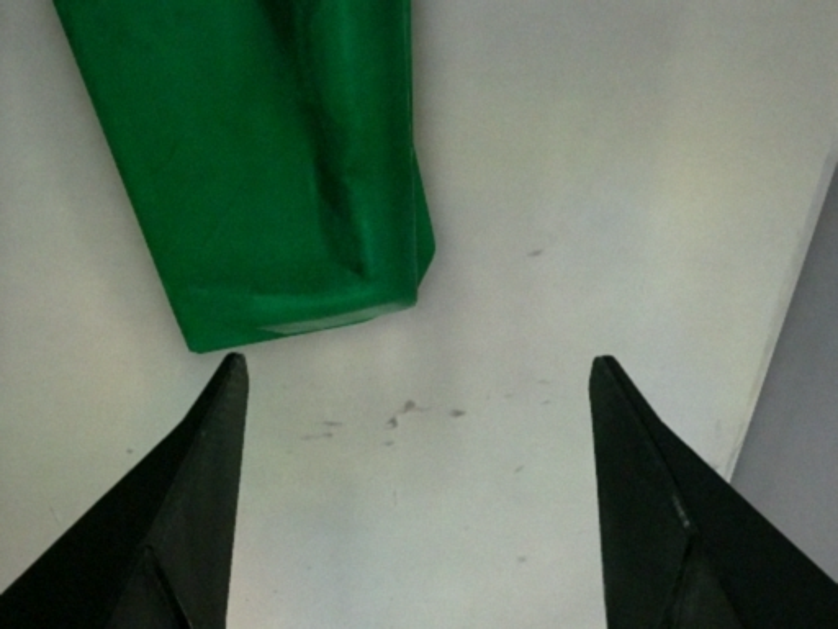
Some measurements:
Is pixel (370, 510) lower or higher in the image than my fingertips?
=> Lower.
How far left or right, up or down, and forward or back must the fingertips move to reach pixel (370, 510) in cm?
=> Left 3.0 cm, down 18.9 cm and forward 11.9 cm.
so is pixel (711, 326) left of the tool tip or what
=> Nope.
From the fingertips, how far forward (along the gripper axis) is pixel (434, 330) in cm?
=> 12.7 cm.
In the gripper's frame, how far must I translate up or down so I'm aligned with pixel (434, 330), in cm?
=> Down 6.3 cm.
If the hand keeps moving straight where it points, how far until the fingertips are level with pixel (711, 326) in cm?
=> 16.8 cm.
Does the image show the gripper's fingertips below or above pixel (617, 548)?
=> Above.
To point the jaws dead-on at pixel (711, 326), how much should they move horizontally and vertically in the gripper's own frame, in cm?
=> Right 17.4 cm and down 8.7 cm.
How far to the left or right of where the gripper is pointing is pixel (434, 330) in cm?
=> Right 0.8 cm.
